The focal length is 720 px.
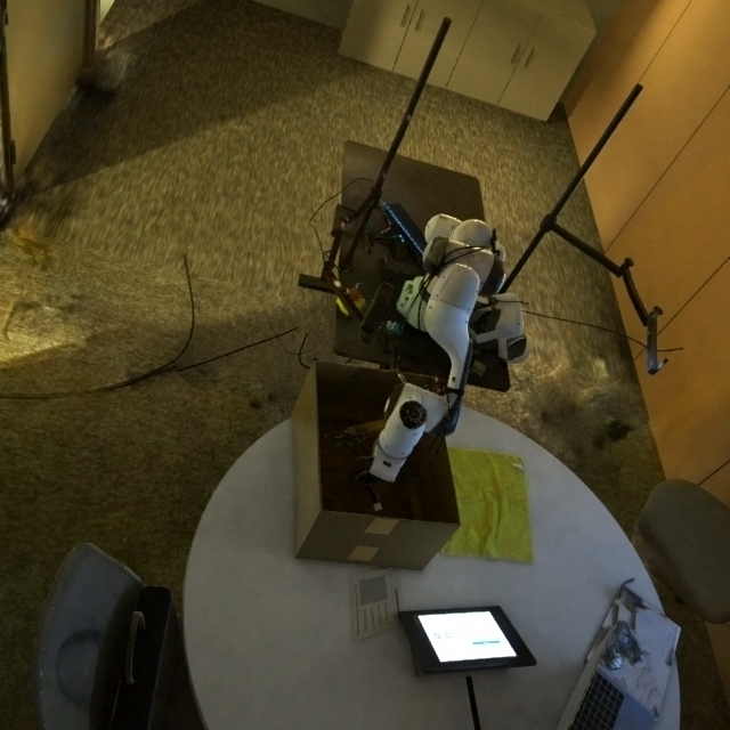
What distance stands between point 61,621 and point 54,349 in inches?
65.53

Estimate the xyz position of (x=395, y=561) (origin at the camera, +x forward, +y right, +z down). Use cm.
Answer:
(188.8, 7.9, 51.3)

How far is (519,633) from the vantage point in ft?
6.285

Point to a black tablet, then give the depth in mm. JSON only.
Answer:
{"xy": [430, 637], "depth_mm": 1768}

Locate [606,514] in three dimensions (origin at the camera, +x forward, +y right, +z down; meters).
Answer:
(2.263, 0.754, 0.469)

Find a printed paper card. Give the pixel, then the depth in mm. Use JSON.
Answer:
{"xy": [368, 614], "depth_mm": 1818}

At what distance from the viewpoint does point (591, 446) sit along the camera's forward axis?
11.306 feet

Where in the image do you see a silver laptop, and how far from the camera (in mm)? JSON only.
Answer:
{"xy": [594, 692], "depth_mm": 1855}

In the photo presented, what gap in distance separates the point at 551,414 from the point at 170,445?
180.2 cm

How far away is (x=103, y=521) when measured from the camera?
249.6cm

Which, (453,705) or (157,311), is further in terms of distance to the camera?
(157,311)

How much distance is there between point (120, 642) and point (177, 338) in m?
1.576

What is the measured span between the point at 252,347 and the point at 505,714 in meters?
1.892

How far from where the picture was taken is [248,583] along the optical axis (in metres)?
1.774

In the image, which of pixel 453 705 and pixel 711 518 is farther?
pixel 711 518

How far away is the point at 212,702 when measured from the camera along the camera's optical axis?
62.37 inches

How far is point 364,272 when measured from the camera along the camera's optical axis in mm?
2543

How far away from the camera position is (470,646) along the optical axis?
1.766m

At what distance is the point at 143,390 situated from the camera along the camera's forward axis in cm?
287.4

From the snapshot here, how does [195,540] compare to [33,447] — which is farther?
[33,447]
